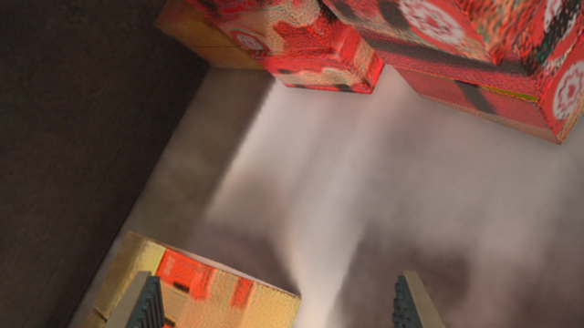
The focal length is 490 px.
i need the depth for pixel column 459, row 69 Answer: About 29.4 cm from the camera.
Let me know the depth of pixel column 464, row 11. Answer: That's 20.1 cm.
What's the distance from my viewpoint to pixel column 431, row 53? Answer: About 29.4 cm from the camera.
